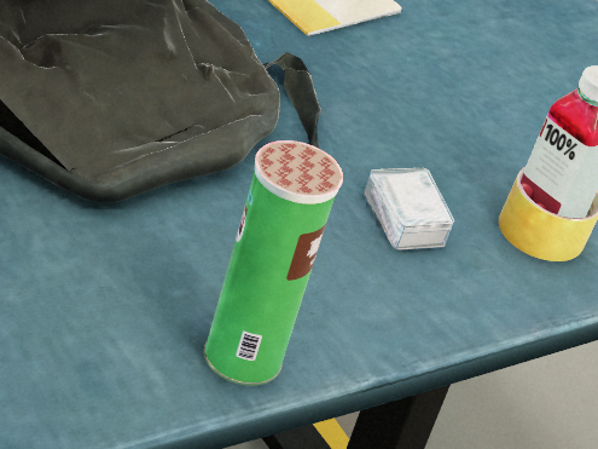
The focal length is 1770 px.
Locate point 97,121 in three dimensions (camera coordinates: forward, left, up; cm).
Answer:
(162.5, 18.5, 9.4)

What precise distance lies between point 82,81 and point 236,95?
0.551 ft

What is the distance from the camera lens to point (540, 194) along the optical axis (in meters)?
1.690

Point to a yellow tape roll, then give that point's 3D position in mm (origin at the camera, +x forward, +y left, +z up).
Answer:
(524, 219), at (1695, -216, 5)

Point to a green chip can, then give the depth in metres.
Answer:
(233, 349), 1.450 metres

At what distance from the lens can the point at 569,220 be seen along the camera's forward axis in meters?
1.678

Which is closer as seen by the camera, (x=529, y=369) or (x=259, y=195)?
(x=259, y=195)

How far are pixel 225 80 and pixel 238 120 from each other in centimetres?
6.7

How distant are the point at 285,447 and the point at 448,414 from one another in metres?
0.306

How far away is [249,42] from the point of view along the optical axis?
1.824 metres

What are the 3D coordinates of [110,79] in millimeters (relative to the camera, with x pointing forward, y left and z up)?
(1664, 177, 136)

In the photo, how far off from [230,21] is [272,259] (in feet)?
1.735

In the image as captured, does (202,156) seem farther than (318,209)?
Yes

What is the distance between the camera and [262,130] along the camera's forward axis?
1.712m

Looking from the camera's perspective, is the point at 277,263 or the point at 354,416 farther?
the point at 354,416

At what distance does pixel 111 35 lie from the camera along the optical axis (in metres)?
1.702

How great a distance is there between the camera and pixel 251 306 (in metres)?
1.420

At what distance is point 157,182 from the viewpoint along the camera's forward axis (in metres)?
1.618

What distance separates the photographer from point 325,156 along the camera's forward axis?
1396 millimetres
